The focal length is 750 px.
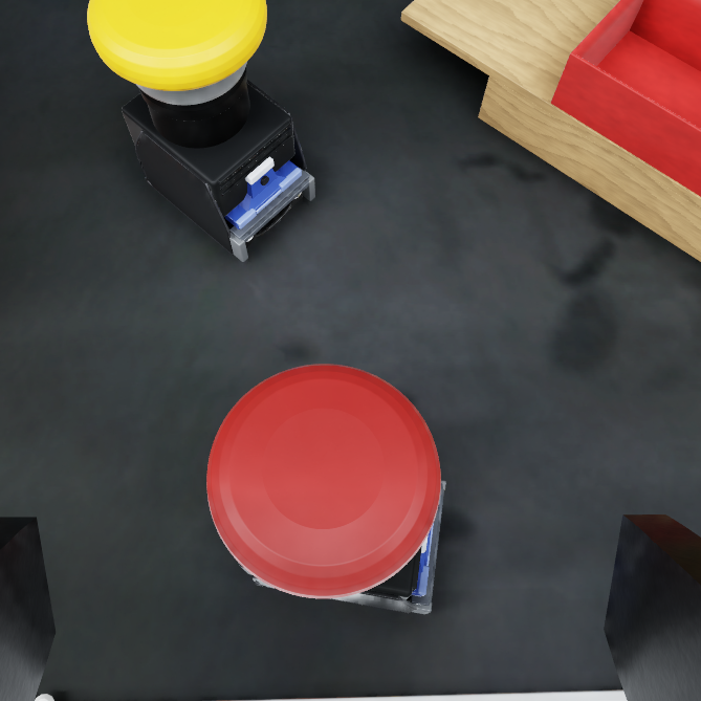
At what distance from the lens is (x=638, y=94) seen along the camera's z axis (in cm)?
19.0

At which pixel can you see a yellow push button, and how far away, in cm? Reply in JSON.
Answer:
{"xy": [201, 36], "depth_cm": 15.7}

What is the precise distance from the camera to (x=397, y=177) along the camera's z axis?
22.9cm

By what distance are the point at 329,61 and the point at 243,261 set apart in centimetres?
7.9

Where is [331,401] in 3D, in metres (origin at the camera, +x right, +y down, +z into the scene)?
(-0.003, 0.009, 0.128)

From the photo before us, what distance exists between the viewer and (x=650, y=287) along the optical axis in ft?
0.711

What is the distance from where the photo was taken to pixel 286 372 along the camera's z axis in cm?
13.2

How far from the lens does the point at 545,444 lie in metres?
0.199

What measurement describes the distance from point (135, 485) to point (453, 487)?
81mm

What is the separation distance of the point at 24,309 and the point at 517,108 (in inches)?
6.04

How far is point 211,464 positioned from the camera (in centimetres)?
12.6

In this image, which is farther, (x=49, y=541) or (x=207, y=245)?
(x=207, y=245)

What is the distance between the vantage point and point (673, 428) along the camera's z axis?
20.1 centimetres

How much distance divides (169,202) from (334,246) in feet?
0.170

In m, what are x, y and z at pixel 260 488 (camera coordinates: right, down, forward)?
(-0.015, 0.022, 0.122)

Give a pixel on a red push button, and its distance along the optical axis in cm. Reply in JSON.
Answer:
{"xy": [284, 453], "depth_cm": 12.4}

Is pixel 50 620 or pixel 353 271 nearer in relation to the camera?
pixel 50 620

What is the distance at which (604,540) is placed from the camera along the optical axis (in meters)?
0.190

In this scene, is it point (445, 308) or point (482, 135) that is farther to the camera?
point (482, 135)
